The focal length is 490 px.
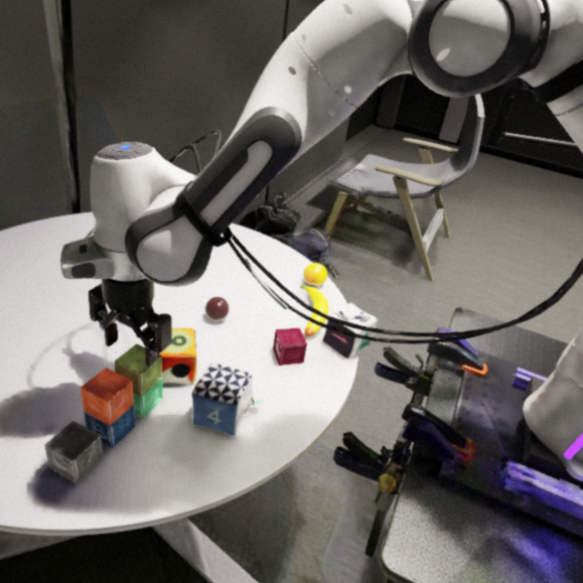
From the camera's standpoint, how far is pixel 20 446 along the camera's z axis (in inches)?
30.94

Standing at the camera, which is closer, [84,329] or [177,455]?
[177,455]

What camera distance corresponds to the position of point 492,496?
0.644 meters

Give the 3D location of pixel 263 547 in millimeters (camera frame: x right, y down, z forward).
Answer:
(-82, 744, 1452)

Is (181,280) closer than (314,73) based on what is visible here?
No

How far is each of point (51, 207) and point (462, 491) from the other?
1.450 m

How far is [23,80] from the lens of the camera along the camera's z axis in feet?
4.370

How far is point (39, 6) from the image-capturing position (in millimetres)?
1296

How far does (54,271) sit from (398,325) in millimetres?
1696

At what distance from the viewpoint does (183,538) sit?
4.659ft

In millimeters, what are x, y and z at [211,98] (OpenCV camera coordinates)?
(-350, -851, 2153)

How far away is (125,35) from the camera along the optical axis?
156.1 centimetres

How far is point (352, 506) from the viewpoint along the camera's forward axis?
1596 mm

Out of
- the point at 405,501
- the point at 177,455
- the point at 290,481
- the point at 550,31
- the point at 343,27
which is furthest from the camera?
the point at 290,481

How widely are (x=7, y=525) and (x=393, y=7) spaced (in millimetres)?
799

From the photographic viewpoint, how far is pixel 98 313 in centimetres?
80.6

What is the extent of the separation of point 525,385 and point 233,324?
23.54 inches

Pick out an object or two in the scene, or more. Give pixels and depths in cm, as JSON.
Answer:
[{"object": "grey cube", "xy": [75, 449], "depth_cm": 73.5}, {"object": "orange cube", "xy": [111, 402], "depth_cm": 75.8}, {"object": "blue cube", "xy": [116, 434], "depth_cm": 80.3}, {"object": "square plush toy", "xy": [213, 394], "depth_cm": 81.8}, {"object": "green cube", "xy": [157, 392], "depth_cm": 88.0}, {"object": "red cube", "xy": [292, 348], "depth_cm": 99.6}]
